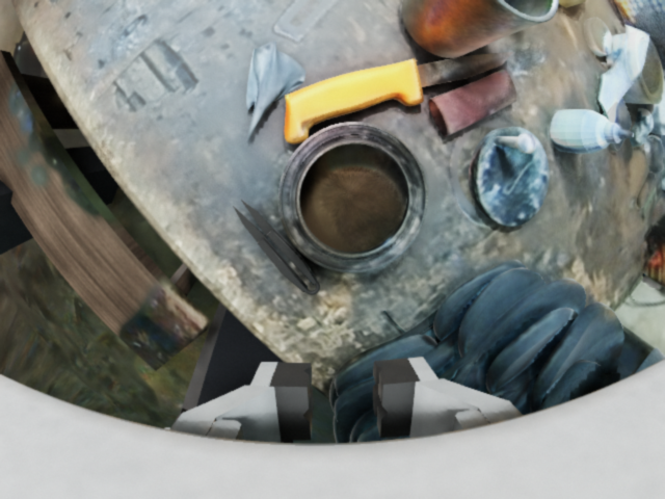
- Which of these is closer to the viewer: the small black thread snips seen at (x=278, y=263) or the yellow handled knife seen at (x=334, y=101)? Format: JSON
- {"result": "yellow handled knife"}
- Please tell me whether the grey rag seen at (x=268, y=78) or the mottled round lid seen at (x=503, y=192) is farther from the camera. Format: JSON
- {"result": "mottled round lid"}
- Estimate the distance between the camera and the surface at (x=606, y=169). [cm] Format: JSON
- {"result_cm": 28.6}
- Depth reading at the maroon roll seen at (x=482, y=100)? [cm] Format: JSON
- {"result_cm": 22.5}
